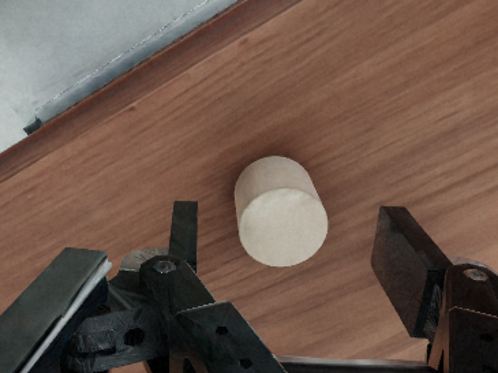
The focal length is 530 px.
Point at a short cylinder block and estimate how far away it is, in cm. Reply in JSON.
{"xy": [283, 219], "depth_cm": 17.0}
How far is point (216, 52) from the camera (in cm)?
17.9
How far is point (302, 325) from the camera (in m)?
0.224
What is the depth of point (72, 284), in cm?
10.7
